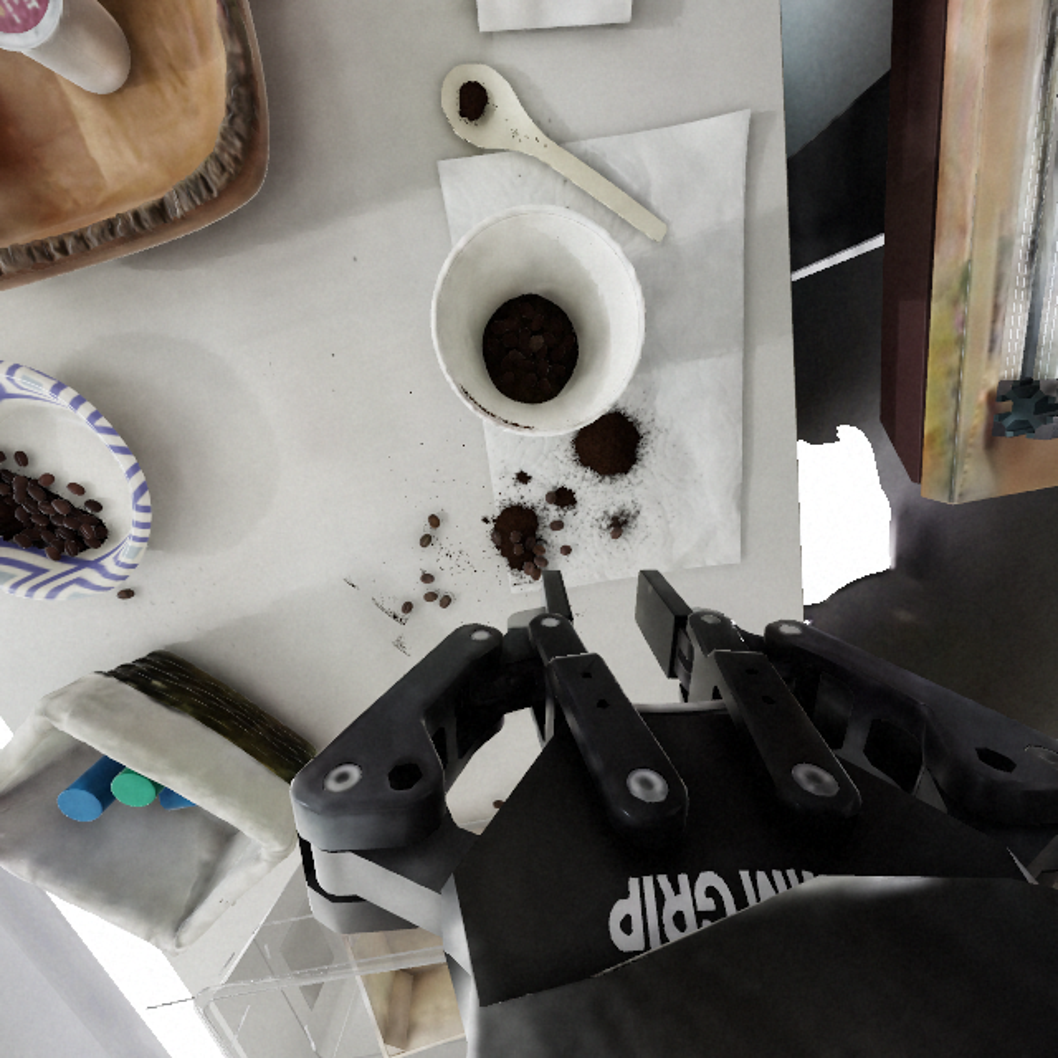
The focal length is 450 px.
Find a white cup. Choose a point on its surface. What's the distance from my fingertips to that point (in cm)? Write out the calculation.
Where the fingertips would meet: pixel (597, 595), depth ≈ 16.9 cm
White cup: pixel (465, 301), depth ≈ 21.8 cm
Forward = object depth - fingertip depth = 21.8 - 16.9 = 4.9 cm
Right of the fingertips ≈ -5.6 cm
Down from the fingertips ≈ -13.4 cm
Distance = √(forward² + right² + down²) = √(4.9² + (-5.6)² + (-13.4)²) = 15.3 cm
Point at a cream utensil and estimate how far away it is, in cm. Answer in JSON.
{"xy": [463, 98], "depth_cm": 25.0}
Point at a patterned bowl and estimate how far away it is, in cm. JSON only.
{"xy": [68, 455], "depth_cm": 30.5}
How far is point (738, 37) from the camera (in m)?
0.253
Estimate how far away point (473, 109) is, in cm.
25.3
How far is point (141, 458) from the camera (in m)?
0.309
